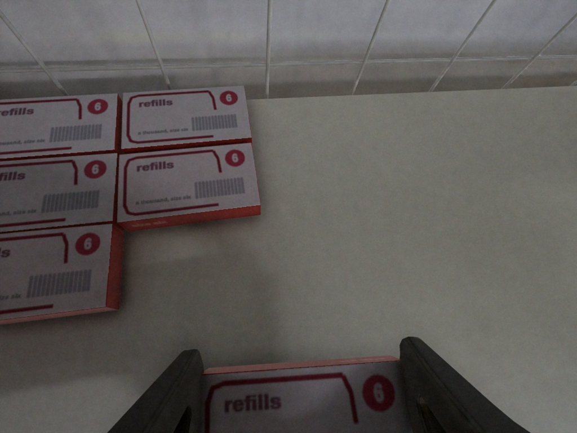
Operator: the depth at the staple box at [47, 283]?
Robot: ~12.3 centimetres
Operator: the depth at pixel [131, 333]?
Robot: ~13.1 centimetres
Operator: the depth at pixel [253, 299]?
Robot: ~14.1 centimetres
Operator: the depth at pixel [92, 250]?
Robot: ~13.0 centimetres
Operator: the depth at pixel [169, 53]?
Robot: ~21.4 centimetres
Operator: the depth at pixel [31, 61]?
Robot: ~20.5 centimetres
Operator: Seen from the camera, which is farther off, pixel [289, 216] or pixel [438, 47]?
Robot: pixel [438, 47]
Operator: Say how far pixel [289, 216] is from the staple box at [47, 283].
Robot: ~10.9 centimetres
